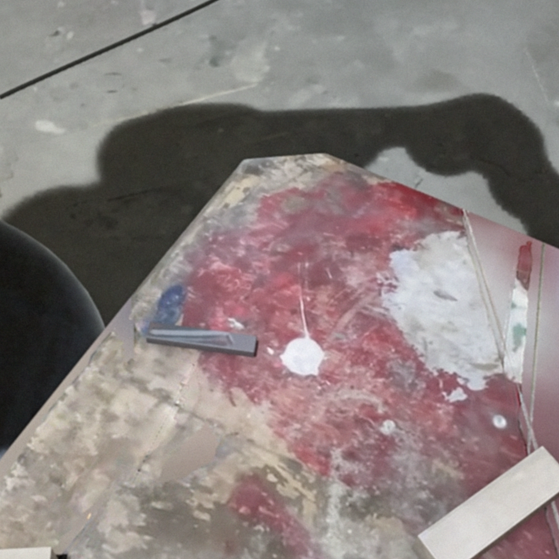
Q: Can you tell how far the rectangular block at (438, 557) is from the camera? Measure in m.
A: 0.402 meters.
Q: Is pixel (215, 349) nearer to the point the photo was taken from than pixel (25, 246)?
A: Yes.
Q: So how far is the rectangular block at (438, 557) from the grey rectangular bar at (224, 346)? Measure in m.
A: 0.160 meters.
